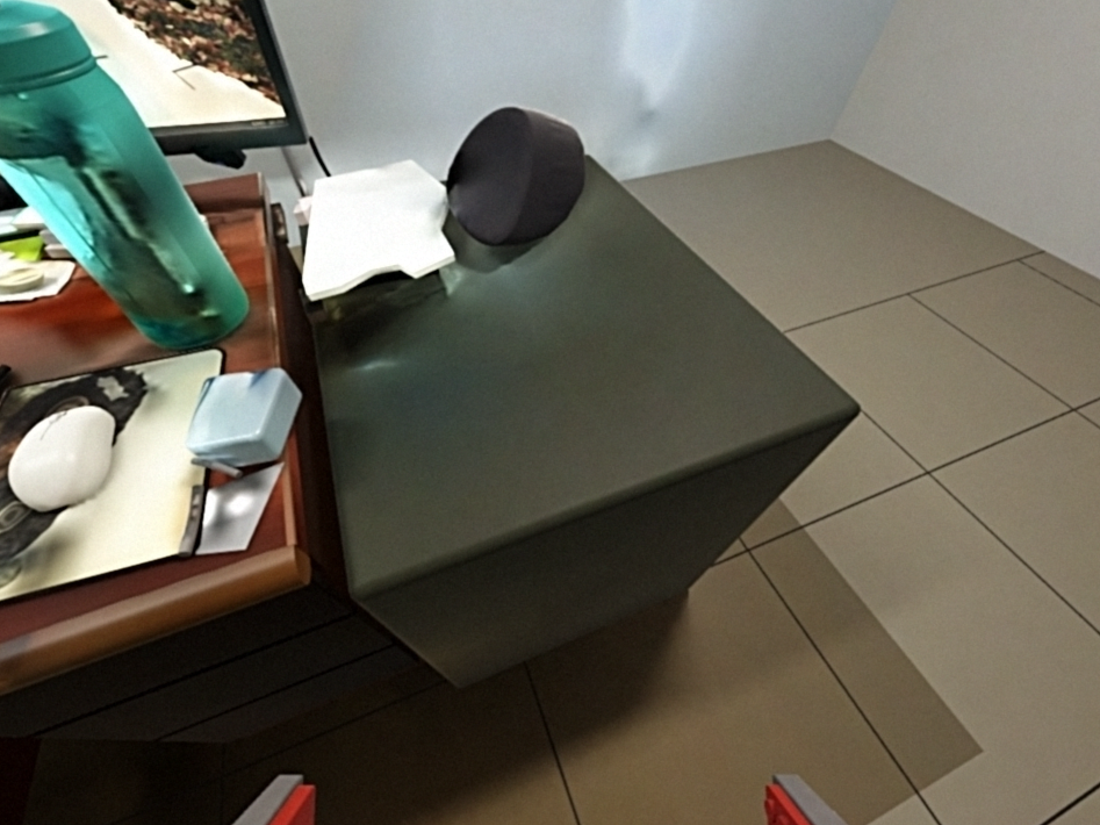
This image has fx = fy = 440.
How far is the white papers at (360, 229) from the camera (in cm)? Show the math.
Actual size ≈ 19.7 cm
Edge pixels: (307, 241), (447, 211)
Apparent size = sqrt((447 - 307)^2 + (241 - 211)^2) = 143 px
Distance = focal length * actual size / apparent size = 440 * 19.7 / 143 = 60.6 cm
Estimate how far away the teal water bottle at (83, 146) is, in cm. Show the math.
Actual size ≈ 11.2 cm
Edge pixels: (19, 193), (135, 109)
Apparent size = sqrt((135 - 19)^2 + (193 - 109)^2) = 143 px
Distance = focal length * actual size / apparent size = 440 * 11.2 / 143 = 34.5 cm
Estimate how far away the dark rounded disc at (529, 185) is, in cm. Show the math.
Actual size ≈ 19.7 cm
Edge pixels: (460, 146), (571, 209)
Apparent size = sqrt((571 - 460)^2 + (209 - 146)^2) = 128 px
Distance = focal length * actual size / apparent size = 440 * 19.7 / 128 = 67.7 cm
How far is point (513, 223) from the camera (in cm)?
61.4
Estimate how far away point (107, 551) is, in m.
0.343
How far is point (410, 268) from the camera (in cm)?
56.2
